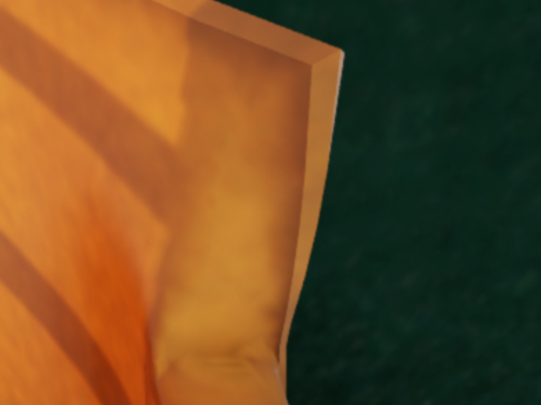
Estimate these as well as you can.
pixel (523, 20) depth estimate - 19.6 centimetres
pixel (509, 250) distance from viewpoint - 21.2 centimetres
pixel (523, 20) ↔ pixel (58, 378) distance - 8.9 centimetres
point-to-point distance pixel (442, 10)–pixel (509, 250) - 4.3 centimetres
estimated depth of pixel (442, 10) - 18.8 centimetres
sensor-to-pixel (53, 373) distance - 14.6 centimetres
